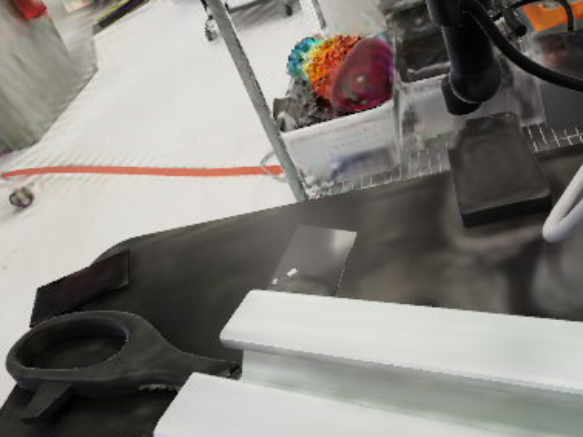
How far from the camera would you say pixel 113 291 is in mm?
257

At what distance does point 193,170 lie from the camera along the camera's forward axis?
1.954 m

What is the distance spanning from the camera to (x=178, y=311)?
234mm

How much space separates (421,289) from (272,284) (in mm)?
54

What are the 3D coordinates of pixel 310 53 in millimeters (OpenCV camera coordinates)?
(45, -378, 1464)

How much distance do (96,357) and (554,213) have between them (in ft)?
0.523

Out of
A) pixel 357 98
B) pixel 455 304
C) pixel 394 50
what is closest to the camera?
pixel 455 304

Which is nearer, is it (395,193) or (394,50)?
(395,193)

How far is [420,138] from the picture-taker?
1283mm

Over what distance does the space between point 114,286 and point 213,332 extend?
0.060 metres

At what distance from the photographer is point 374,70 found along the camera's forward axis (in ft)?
4.307

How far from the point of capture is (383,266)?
8.35 inches

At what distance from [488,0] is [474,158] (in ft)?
0.176

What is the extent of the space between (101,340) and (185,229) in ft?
0.199

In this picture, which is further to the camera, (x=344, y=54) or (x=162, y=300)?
(x=344, y=54)

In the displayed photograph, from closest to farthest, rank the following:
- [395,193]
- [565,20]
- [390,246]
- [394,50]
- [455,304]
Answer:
[455,304]
[390,246]
[395,193]
[565,20]
[394,50]

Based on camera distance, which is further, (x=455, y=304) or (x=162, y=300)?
(x=162, y=300)

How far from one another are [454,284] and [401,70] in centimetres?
153.9

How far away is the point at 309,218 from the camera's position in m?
0.251

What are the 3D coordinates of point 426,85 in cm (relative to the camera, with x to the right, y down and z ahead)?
(26.9, -26.5, 125.8)

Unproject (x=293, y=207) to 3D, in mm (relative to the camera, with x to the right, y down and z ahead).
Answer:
(1, -4, 261)

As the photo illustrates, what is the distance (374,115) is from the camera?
1.243 meters

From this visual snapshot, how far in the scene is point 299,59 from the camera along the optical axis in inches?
57.00
